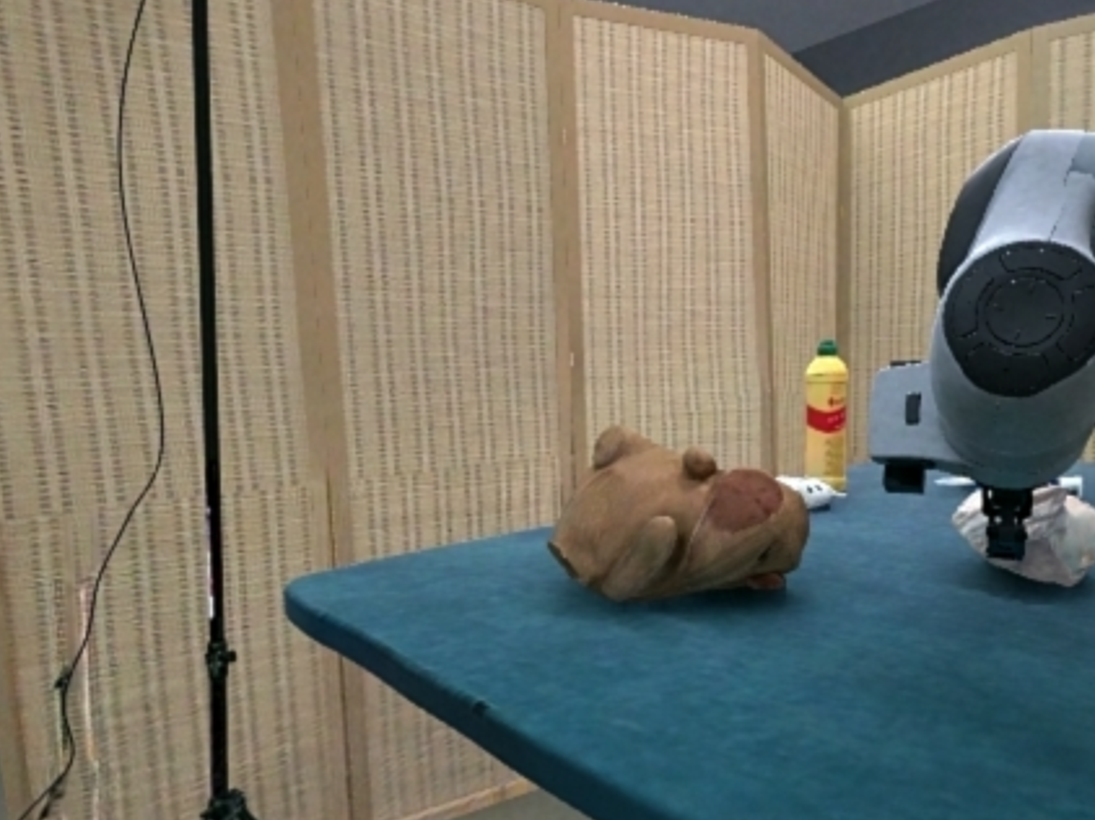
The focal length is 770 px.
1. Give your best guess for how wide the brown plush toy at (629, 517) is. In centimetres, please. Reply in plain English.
About 13 centimetres, judging by the image.
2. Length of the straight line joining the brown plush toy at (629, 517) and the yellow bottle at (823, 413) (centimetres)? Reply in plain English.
Somewhere around 61 centimetres.
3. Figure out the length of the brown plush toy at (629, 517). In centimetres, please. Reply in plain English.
About 20 centimetres.
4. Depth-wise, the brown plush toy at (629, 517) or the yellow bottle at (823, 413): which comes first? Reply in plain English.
The brown plush toy is the nearer one.
